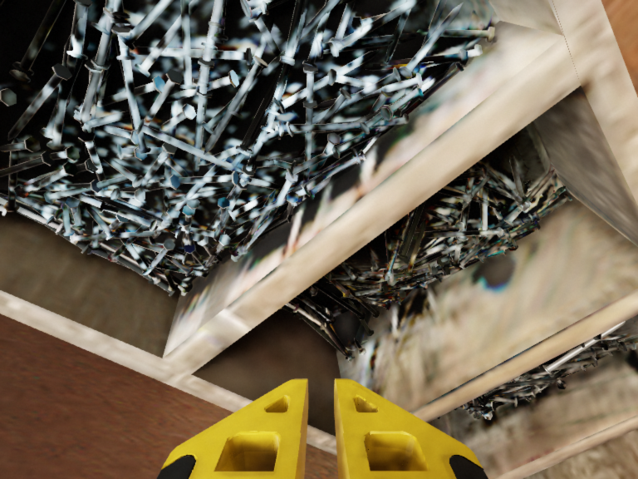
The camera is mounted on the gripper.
Along the camera's viewing axis, the spot at (61, 263) is 113 mm out.
In camera coordinates, the spot at (92, 9) has a depth of 75 mm.
Between the spot at (13, 346) and the nail at pixel (90, 91), the nearer to the camera turns out to be the nail at pixel (90, 91).
From the viewpoint of this photo, the spot at (558, 362) is 181 mm away.
The spot at (71, 370) lies at roughly 216 mm from the camera.
